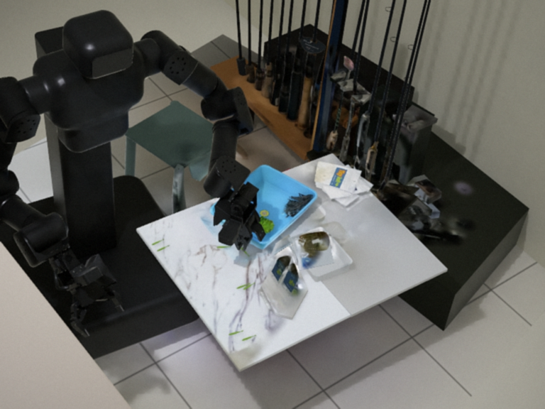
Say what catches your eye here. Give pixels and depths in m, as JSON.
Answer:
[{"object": "green plastic stool", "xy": [171, 143], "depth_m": 3.496}, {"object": "fishing rod", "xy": [362, 146], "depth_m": 3.180}]

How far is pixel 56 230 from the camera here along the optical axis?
8.104 feet

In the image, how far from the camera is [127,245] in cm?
318.4

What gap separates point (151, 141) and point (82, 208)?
23.11 inches

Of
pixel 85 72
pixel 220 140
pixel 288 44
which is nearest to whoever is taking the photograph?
pixel 85 72

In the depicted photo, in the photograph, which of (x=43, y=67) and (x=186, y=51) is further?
(x=186, y=51)

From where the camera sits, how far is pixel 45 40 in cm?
262.1

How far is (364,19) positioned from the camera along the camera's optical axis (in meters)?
2.91

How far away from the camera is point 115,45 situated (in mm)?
2355

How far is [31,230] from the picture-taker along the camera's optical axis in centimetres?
244.4

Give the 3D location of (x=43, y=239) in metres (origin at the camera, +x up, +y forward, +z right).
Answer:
(-0.090, 2.451, -0.589)

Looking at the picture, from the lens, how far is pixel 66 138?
260.0 centimetres

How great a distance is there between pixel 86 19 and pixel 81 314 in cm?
75.6

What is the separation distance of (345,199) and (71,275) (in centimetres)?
104.9

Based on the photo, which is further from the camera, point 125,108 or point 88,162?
point 88,162

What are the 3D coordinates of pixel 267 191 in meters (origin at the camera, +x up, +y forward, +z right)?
(0.044, 3.160, -0.015)

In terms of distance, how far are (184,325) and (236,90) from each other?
829mm

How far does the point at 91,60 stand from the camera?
2.34 metres
